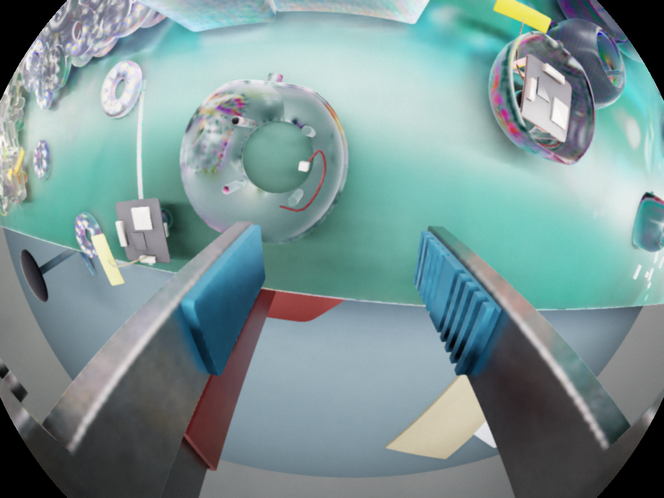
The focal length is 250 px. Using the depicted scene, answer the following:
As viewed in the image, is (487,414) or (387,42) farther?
(387,42)

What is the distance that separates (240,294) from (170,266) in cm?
12.8

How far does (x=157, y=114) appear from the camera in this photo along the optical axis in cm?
11.3

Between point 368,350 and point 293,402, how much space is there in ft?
2.329

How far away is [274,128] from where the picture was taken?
0.120m

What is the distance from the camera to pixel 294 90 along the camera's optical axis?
0.082 meters

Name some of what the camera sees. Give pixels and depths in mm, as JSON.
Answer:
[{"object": "translucent housing", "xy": [241, 107], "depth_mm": 102}, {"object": "pale ring", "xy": [118, 107], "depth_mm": 103}, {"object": "circuit board", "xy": [134, 233], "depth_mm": 114}]

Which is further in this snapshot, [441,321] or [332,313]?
[332,313]

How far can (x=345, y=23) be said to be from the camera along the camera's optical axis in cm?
9.5

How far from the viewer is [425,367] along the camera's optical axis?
4.271ft

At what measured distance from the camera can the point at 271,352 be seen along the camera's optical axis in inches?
49.41

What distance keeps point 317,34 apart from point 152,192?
13.9cm

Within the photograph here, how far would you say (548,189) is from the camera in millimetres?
126

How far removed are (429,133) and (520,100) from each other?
63 millimetres

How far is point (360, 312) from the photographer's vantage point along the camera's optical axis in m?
1.133

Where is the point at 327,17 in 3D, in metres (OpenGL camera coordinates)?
(-0.003, 0.124, -0.093)

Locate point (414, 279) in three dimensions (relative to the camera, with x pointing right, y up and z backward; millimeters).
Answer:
(30, -11, -87)

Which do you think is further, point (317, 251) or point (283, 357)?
point (283, 357)
